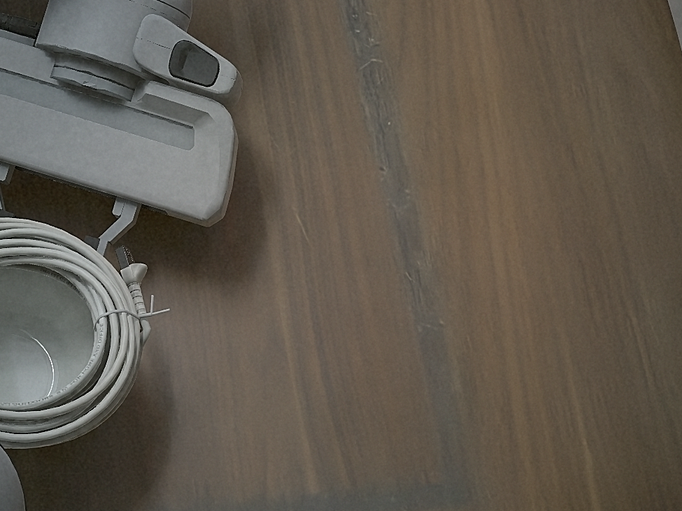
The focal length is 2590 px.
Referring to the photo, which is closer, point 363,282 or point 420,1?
point 363,282

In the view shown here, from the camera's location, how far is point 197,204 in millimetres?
1597

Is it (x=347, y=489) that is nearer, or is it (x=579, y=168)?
(x=347, y=489)

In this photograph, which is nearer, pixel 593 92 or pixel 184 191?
pixel 184 191

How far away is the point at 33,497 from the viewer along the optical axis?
1.565 m

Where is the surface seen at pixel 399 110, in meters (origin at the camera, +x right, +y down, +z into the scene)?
(0.039, -0.097, 1.725)

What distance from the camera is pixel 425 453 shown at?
1607 millimetres

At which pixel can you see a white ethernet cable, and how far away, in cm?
(22,244), 154.7 cm

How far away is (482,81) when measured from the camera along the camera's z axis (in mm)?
1744

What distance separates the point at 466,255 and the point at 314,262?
100 millimetres

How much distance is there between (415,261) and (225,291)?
0.413ft

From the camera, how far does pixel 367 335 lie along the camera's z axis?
1642mm

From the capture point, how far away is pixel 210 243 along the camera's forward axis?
1.662m

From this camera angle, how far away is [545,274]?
1.677 m

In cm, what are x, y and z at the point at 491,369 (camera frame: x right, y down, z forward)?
(9.5, 7.2, 164.0)

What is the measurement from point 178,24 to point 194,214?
0.120 m

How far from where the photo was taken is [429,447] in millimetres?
1609

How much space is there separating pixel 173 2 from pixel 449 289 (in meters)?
0.257
